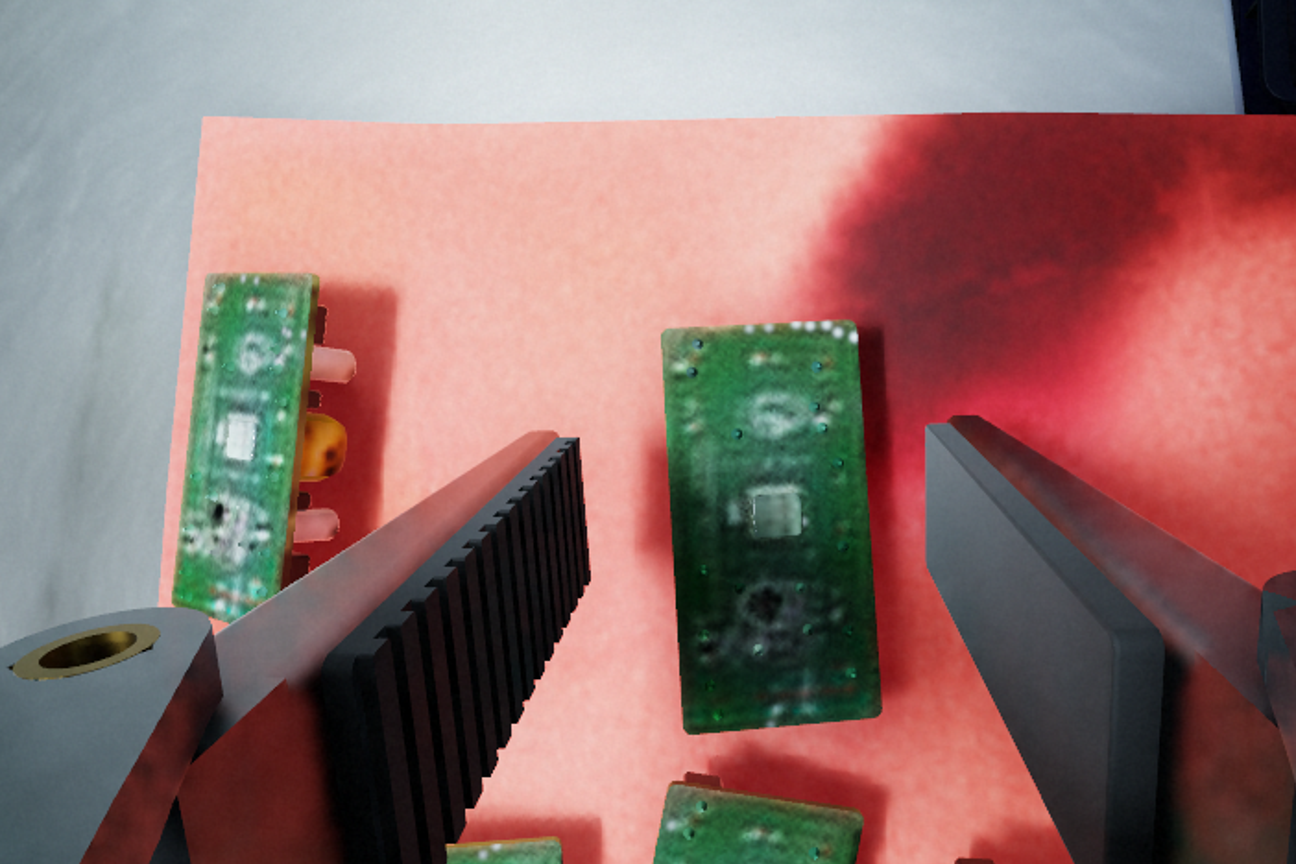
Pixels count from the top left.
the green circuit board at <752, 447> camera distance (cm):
12
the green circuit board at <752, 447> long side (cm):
6
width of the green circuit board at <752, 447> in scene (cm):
3
